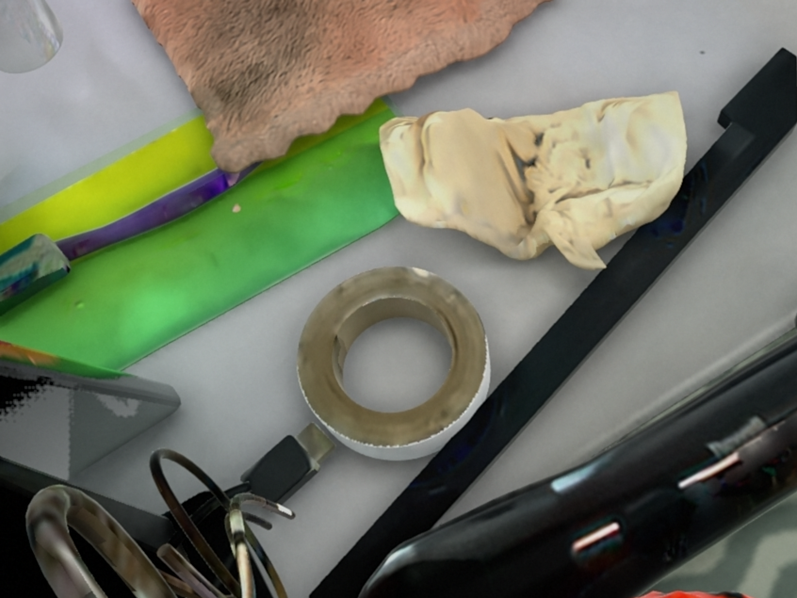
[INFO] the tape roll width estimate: 5.6 cm
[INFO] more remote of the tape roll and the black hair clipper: the tape roll
